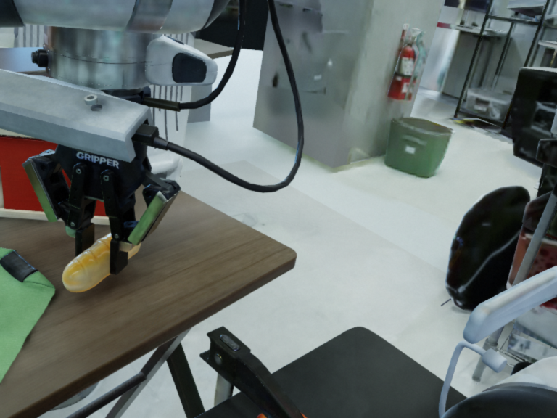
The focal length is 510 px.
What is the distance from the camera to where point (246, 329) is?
1.563 meters

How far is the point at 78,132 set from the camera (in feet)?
1.070

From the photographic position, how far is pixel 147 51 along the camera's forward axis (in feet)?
1.262

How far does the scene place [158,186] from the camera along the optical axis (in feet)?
1.437

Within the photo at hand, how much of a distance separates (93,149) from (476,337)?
9.99 inches

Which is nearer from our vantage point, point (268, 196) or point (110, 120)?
point (110, 120)

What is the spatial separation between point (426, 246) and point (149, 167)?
1973 mm

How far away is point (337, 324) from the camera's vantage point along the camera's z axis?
5.453ft

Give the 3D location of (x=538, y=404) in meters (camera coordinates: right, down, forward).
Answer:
(0.119, 0.090, 0.236)

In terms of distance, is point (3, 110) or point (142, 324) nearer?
point (3, 110)

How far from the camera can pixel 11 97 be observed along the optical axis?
33.7 centimetres

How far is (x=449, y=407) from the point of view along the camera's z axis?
1.362 ft

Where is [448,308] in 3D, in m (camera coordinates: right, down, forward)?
(0.611, 0.358, 1.847)

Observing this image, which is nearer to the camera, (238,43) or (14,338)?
(238,43)

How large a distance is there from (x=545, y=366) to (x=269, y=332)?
133.2 centimetres

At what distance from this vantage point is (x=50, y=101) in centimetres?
33.7

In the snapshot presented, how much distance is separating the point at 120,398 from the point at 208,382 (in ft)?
1.498
